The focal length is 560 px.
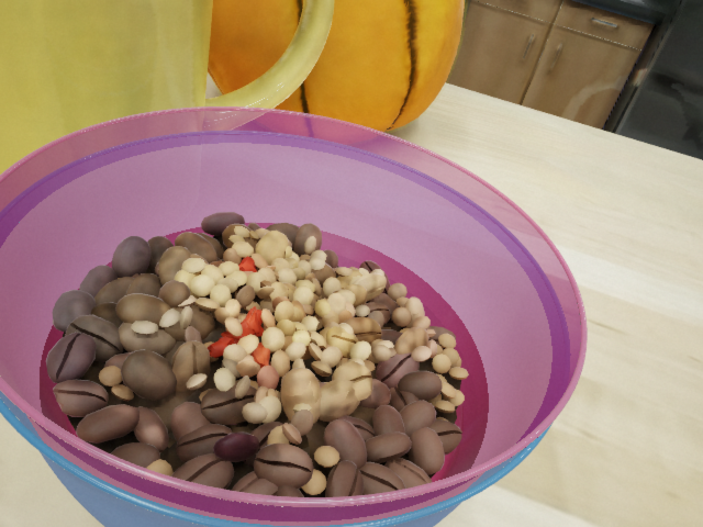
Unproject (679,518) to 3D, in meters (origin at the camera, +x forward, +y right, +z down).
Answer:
(0.144, 0.085, 0.066)

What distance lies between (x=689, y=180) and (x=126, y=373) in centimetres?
34.1

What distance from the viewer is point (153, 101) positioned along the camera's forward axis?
15.8 centimetres

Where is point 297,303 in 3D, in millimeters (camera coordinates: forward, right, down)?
(134, -13, 10)

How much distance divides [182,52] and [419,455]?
12.5 cm

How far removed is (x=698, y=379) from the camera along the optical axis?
7.47 inches

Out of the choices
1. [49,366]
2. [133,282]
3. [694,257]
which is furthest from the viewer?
[694,257]

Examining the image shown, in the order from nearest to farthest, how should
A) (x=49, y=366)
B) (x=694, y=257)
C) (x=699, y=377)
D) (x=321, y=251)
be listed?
1. (x=49, y=366)
2. (x=321, y=251)
3. (x=699, y=377)
4. (x=694, y=257)

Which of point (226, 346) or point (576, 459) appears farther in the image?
point (576, 459)

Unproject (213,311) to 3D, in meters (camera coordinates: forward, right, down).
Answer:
(0.131, -0.032, 0.011)

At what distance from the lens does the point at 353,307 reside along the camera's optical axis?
0.144 meters

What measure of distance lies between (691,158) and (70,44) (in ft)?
1.218

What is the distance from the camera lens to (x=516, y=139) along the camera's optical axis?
1.093 feet

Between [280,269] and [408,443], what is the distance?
5.8 cm

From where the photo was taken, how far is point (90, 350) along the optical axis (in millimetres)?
111

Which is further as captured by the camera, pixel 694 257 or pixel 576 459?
pixel 694 257

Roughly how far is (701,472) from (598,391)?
3.4cm

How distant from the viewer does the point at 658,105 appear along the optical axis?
191.1 cm

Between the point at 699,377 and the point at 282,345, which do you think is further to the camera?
the point at 699,377

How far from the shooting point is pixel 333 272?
0.160 metres

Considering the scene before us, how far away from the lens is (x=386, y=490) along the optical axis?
10.3 centimetres

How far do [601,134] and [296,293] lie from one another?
1.008 feet

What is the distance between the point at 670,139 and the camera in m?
1.941
